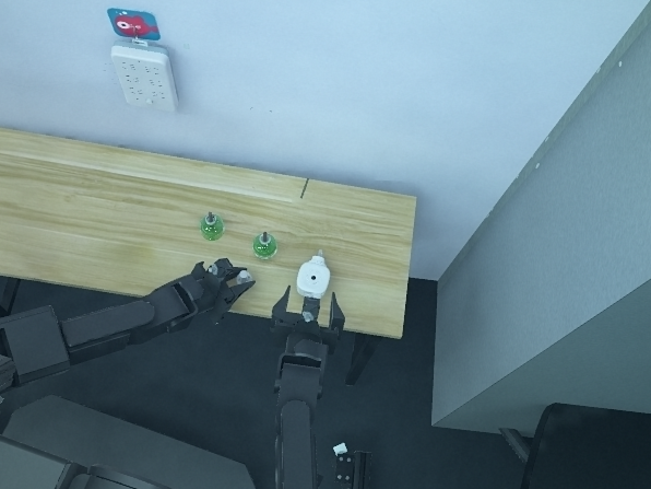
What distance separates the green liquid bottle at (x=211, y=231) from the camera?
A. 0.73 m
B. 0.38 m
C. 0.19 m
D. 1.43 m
D. 1.43 m
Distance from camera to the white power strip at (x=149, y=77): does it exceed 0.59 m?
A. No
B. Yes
B. Yes
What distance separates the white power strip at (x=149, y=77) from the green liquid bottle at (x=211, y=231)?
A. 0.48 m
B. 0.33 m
B. 0.33 m
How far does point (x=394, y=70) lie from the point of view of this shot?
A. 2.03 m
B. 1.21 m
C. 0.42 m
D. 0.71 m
B. 1.21 m
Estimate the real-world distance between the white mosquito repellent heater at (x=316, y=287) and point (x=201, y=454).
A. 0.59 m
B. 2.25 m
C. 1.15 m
A. 0.59 m
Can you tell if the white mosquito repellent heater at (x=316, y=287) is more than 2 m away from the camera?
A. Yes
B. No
B. No
